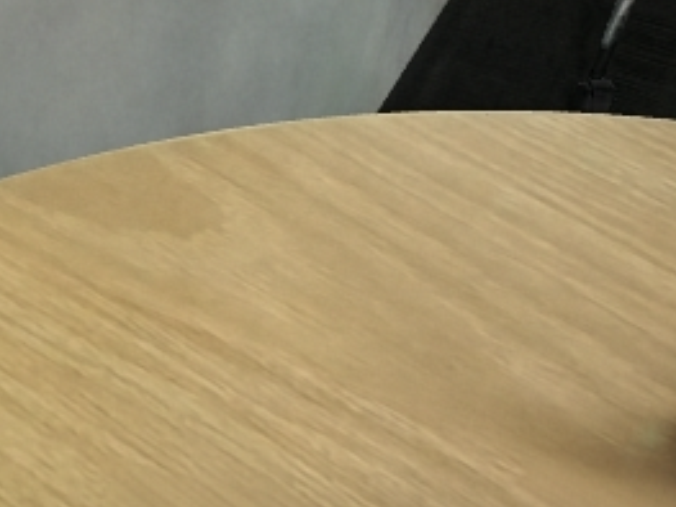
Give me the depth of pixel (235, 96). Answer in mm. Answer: 735 mm.
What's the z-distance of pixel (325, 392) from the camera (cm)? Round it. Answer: 21 cm.
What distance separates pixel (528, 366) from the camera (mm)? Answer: 223 mm.
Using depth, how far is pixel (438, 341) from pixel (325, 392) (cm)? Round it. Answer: 3 cm.
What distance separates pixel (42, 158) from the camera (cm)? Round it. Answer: 48 cm.
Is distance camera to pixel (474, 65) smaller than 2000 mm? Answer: Yes.
